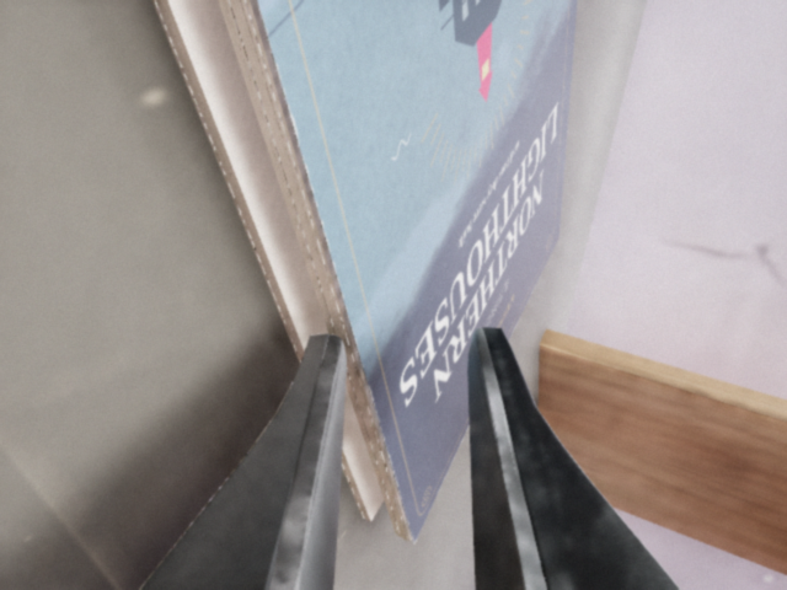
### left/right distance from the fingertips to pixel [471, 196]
right by 18 millimetres

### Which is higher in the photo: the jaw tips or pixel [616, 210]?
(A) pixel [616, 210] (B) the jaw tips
A

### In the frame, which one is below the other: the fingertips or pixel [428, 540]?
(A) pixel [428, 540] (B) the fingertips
A

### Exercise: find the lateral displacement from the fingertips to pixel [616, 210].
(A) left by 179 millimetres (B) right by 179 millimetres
B

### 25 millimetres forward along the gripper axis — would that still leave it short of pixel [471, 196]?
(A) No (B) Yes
B

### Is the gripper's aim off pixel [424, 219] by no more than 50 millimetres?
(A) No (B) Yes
B

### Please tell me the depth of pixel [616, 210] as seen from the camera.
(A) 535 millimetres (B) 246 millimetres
A

